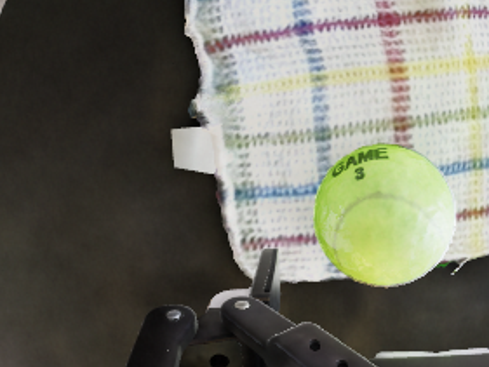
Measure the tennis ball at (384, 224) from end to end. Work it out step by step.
True span ≈ 6.5 cm
Endpoints: (384, 142), (384, 286)
Span in the image = 286 − 142 = 144 px
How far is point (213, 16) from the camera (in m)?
0.195
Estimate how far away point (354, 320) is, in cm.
27.3
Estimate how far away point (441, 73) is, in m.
0.208
